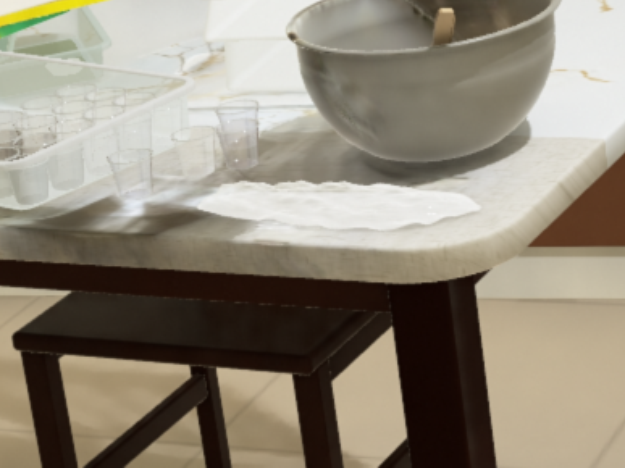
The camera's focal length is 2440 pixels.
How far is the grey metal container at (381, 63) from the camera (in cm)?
223.7
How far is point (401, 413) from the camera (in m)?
3.684
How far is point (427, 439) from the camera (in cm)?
220.8
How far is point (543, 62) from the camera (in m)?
2.230
